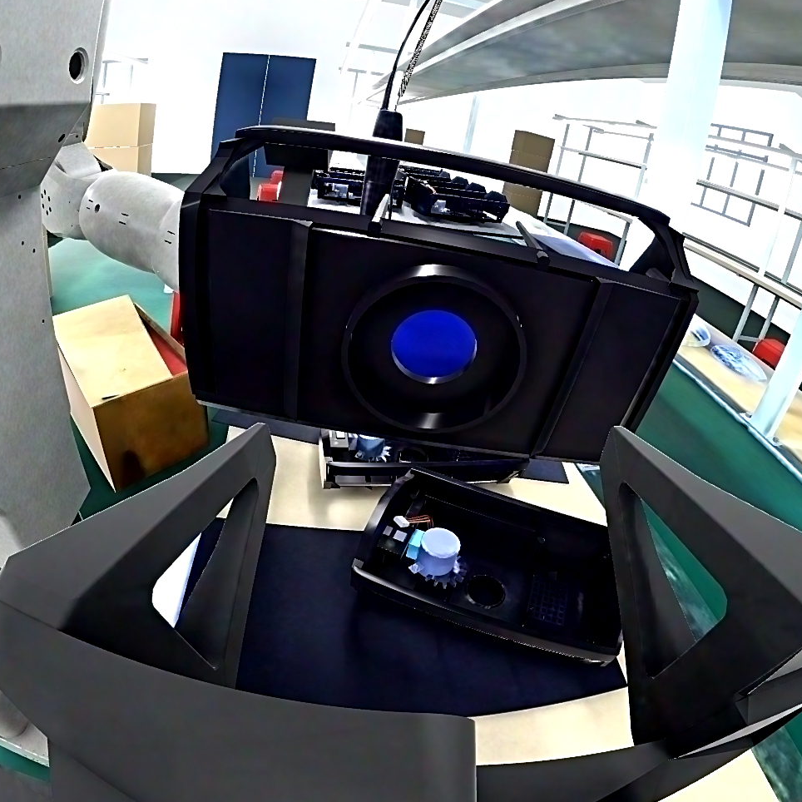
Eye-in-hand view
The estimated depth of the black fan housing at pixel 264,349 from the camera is 15.5 centimeters.
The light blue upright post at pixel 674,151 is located 40.6 centimeters from the end effector's fingertips.
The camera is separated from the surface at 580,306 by 14.5 centimeters.
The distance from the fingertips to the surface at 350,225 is 7.0 centimeters.
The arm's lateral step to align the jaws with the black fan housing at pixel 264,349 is 6.1 centimeters to the left.
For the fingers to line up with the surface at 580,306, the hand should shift 4.7 centimeters to the right.
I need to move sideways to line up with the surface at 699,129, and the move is 25.3 centimeters to the right.
